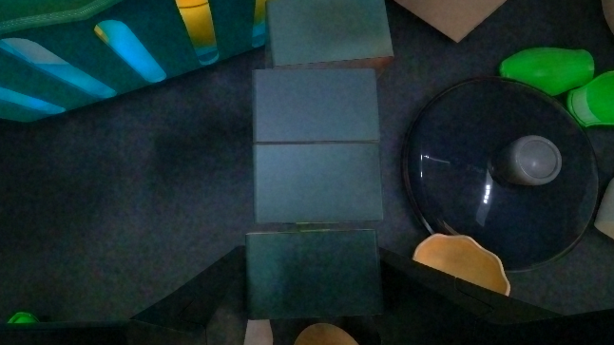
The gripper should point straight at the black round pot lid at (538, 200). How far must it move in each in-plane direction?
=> 139 millimeters right and 1 millimeter up.
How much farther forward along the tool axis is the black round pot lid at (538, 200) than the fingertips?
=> 62 millimeters.
